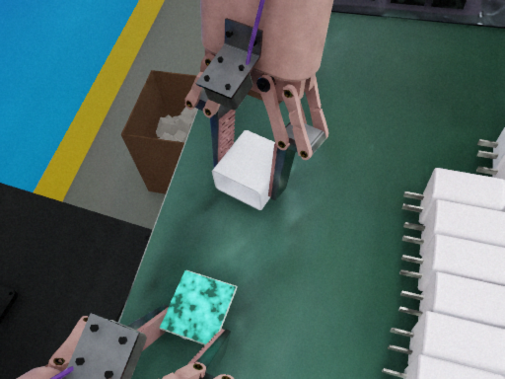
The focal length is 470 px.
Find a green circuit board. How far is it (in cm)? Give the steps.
Pixel: (200, 294)
Edge pixels: (186, 339), (210, 277)
Apparent span = sqrt((210 - 186)^2 + (339 - 277)^2) = 66 px
True span ≈ 4.8 cm
Depth = focal length * true span / apparent span = 470 * 4.8 / 66 = 34.2 cm
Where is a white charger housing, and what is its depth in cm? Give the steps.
Pixel: (236, 176)
Edge pixels: (234, 197), (264, 138)
Apparent span = sqrt((264 - 234)^2 + (197 - 138)^2) = 66 px
True span ≈ 5.7 cm
Depth = focal length * true span / apparent span = 470 * 5.7 / 66 = 40.6 cm
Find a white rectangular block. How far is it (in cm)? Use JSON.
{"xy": [436, 293], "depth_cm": 31.4}
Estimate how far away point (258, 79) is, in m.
0.317
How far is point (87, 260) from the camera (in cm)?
89.4
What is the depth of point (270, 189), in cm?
38.8
